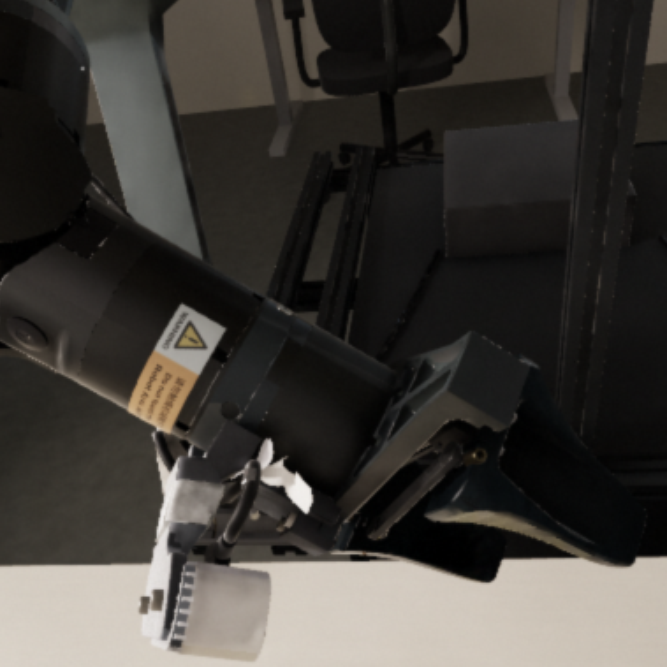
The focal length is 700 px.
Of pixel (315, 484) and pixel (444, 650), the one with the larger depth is pixel (444, 650).
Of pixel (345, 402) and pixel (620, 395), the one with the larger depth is pixel (620, 395).
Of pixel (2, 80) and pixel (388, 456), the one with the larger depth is pixel (2, 80).
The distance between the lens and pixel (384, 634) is 49.6 cm.
